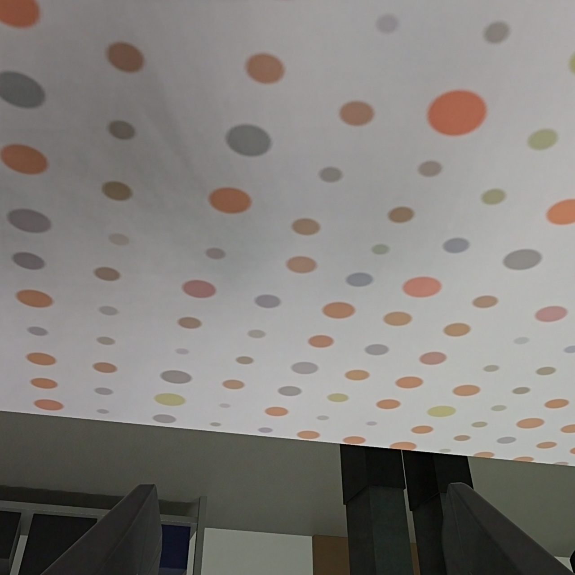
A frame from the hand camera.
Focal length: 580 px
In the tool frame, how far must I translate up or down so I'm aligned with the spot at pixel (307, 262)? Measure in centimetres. The gripper should go 3.0 centimetres up.
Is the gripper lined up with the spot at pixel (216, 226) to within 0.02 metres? No.
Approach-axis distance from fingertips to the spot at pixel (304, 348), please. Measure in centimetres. Close to 6.4 centimetres.
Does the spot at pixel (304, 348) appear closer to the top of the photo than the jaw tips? Yes.
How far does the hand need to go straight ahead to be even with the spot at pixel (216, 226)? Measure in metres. 0.041 metres in the pointing direction.
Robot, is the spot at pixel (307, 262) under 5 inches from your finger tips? Yes.
